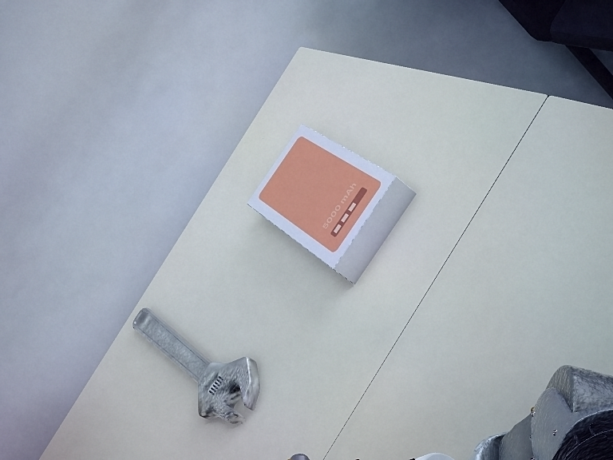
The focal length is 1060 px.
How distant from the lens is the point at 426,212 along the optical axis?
942mm

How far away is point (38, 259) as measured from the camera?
1131mm

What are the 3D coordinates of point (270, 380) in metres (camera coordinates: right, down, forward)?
(-0.033, 0.138, 0.972)

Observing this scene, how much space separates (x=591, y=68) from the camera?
147.0 centimetres

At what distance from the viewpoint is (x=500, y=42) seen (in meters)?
1.416

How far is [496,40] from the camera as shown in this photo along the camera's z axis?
55.54 inches

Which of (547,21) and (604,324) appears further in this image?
(547,21)

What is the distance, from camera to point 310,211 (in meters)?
1.006

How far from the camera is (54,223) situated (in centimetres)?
113.1

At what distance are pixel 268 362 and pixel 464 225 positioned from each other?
0.229m

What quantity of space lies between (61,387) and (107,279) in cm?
13.0

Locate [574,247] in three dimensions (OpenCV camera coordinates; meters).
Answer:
(0.204, 0.014, 0.808)

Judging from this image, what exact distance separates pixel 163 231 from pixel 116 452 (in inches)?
10.18

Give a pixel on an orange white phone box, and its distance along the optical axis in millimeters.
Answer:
(328,220), 980 millimeters

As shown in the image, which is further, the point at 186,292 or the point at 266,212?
the point at 186,292

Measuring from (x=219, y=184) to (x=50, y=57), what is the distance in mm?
236

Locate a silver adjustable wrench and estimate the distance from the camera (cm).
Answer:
[222, 394], 98.8 cm

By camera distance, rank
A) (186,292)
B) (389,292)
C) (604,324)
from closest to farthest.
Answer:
1. (604,324)
2. (389,292)
3. (186,292)

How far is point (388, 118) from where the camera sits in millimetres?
1049
